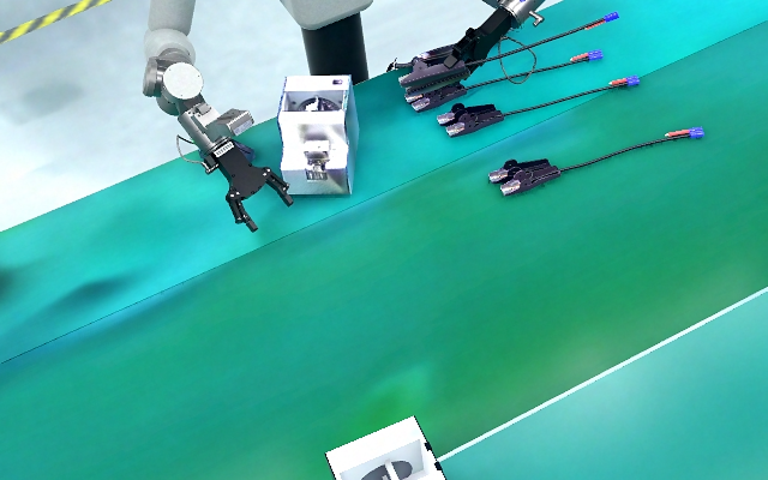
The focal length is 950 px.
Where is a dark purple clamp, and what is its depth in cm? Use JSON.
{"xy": [439, 79], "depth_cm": 166.8}
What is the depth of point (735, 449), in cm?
139.5
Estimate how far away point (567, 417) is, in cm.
145.3
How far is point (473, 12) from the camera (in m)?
3.281
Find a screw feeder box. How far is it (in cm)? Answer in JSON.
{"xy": [316, 150], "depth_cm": 171.8}
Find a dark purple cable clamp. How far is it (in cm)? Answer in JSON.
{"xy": [533, 174], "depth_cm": 175.6}
